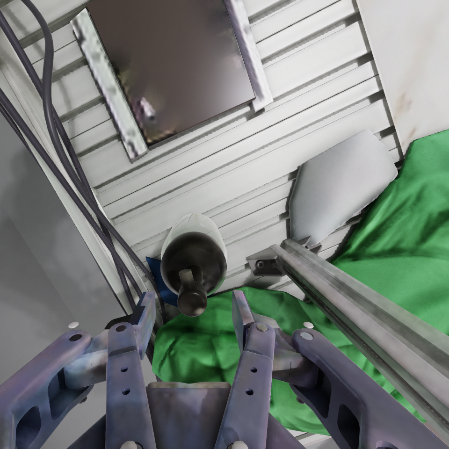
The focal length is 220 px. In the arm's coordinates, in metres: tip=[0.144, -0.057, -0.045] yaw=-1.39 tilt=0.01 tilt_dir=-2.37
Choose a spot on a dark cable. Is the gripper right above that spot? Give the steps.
Dark cable: pixel (47, 79)
Going straight down, the gripper lands at: (194, 290)
Gap right in the picture ~ -0.109 m
Gap up in the picture ~ 0.156 m
Picture right, in the arm's axes = (cos(yaw), sin(yaw)) = (cos(-1.39), sin(-1.39)) = (0.180, -0.984)
Picture up, in the arm's axes = (-sin(yaw), cos(yaw)) = (0.984, 0.180)
Move = gap right * picture right + gap up * picture up = -0.109 * (0.180, -0.984) + 0.156 * (0.984, 0.180) = (0.134, 0.135) m
Goal = tip + move = (0.144, -0.057) + (0.134, 0.135) = (0.278, 0.078) m
Distance to move = sqrt(0.134**2 + 0.135**2) = 0.190 m
Lined up (within 0.02 m)? 0.190 >= 0.02, so no
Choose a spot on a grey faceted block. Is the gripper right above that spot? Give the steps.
Grey faceted block: pixel (349, 181)
Going straight down, the gripper lands at: (194, 290)
Gap right in the picture ~ 0.184 m
Gap up in the picture ~ 0.082 m
Picture right, in the arm's axes = (cos(yaw), sin(yaw)) = (cos(-1.39), sin(-1.39)) = (0.180, -0.984)
Picture up, in the arm's axes = (-sin(yaw), cos(yaw)) = (0.984, 0.180)
Move = gap right * picture right + gap up * picture up = 0.184 * (0.180, -0.984) + 0.082 * (0.984, 0.180) = (0.114, -0.166) m
Goal = tip + move = (0.144, -0.057) + (0.114, -0.166) = (0.258, -0.223) m
Distance to move = sqrt(0.114**2 + (-0.166)**2) = 0.201 m
Lined up (within 0.02 m)? 0.201 >= 0.02, so no
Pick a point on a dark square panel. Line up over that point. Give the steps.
Dark square panel: pixel (171, 50)
Going straight down, the gripper lands at: (194, 290)
Gap right in the picture ~ -0.026 m
Gap up in the picture ~ 0.223 m
Picture right, in the arm's axes = (cos(yaw), sin(yaw)) = (cos(-1.39), sin(-1.39)) = (0.180, -0.984)
Picture up, in the arm's axes = (-sin(yaw), cos(yaw)) = (0.984, 0.180)
Move = gap right * picture right + gap up * picture up = -0.026 * (0.180, -0.984) + 0.223 * (0.984, 0.180) = (0.215, 0.066) m
Goal = tip + move = (0.144, -0.057) + (0.215, 0.066) = (0.359, 0.009) m
Distance to move = sqrt(0.215**2 + 0.066**2) = 0.225 m
Lined up before the move (within 0.02 m)? 0.225 >= 0.02, so no
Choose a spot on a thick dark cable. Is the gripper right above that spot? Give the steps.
Thick dark cable: pixel (0, 17)
Going straight down, the gripper lands at: (194, 290)
Gap right in the picture ~ -0.159 m
Gap up in the picture ~ 0.213 m
Picture right, in the arm's axes = (cos(yaw), sin(yaw)) = (cos(-1.39), sin(-1.39)) = (0.180, -0.984)
Picture up, in the arm's axes = (-sin(yaw), cos(yaw)) = (0.984, 0.180)
Move = gap right * picture right + gap up * picture up = -0.159 * (0.180, -0.984) + 0.213 * (0.984, 0.180) = (0.181, 0.195) m
Goal = tip + move = (0.144, -0.057) + (0.181, 0.195) = (0.325, 0.138) m
Distance to move = sqrt(0.181**2 + 0.195**2) = 0.266 m
Lined up (within 0.02 m)? 0.266 >= 0.02, so no
